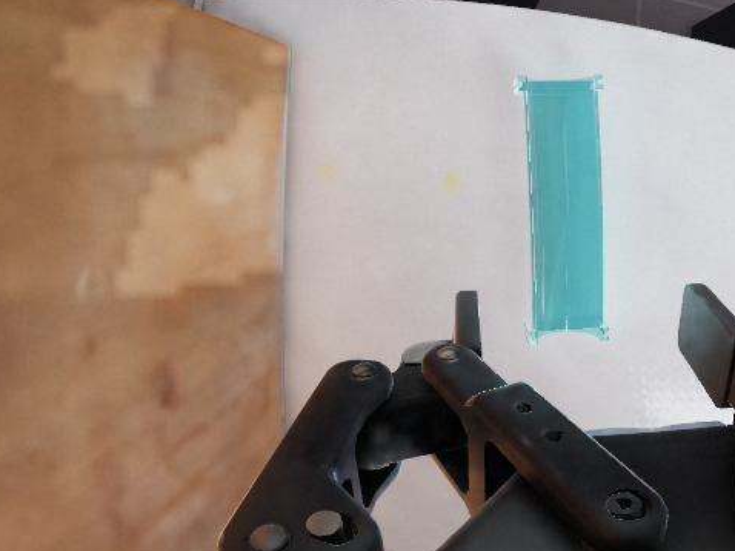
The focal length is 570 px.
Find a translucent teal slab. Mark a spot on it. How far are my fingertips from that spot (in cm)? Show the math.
Where the fingertips would meet: pixel (580, 308), depth ≈ 17.0 cm
Translucent teal slab: pixel (568, 150), depth ≈ 28.7 cm
Forward = object depth - fingertip depth = 28.7 - 17.0 = 11.7 cm
Right of the fingertips ≈ 2.3 cm
Down from the fingertips ≈ -7.9 cm
Distance = sqrt(forward^2 + right^2 + down^2) = sqrt(11.7^2 + 2.3^2 + (-7.9)^2) = 14.3 cm
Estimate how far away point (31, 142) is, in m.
0.128
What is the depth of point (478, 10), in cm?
27.7
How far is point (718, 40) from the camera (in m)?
0.859
